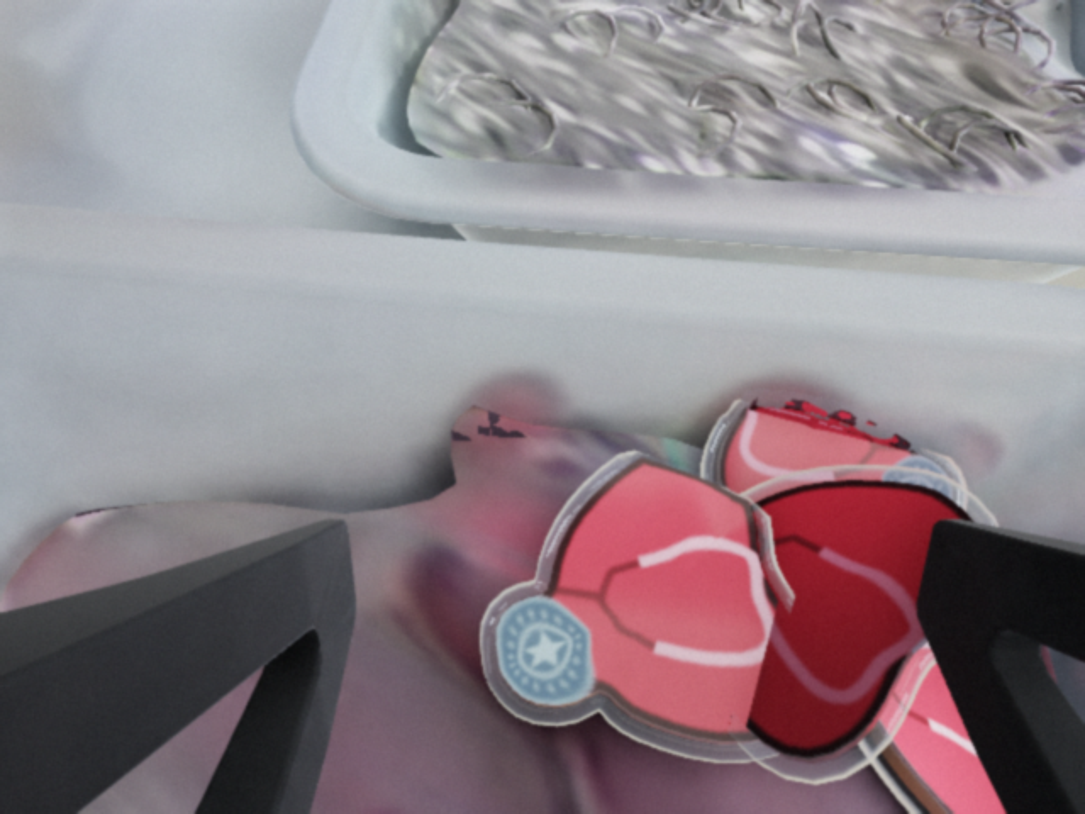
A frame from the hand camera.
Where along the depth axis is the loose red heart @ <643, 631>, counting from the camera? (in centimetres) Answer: ~12.1 cm
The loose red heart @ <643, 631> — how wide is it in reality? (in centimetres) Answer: ~4.0 cm
